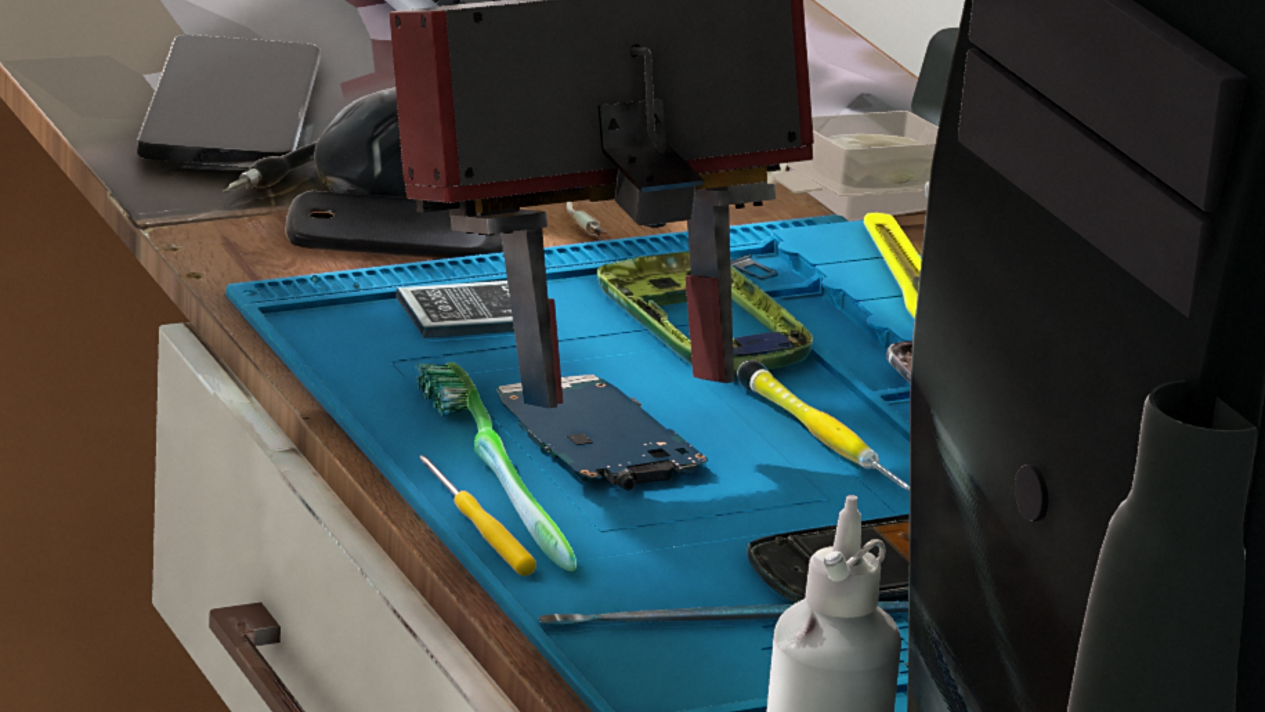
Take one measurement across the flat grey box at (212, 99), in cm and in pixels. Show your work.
True size ~ 7.3 cm
Edge pixels: (153, 95), (306, 107)
Size in the image = sqrt((306 - 153)**2 + (107 - 95)**2) = 153 px
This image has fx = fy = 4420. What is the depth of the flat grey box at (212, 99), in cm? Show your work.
Depth = focal length * true size / size in the image = 4420 * 7.3 / 153 = 210.9 cm
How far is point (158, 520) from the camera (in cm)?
194.2
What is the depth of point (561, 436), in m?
1.781
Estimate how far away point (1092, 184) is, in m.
1.329
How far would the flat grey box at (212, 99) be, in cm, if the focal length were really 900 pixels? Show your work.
Depth = focal length * true size / size in the image = 900 * 7.3 / 153 = 42.9 cm
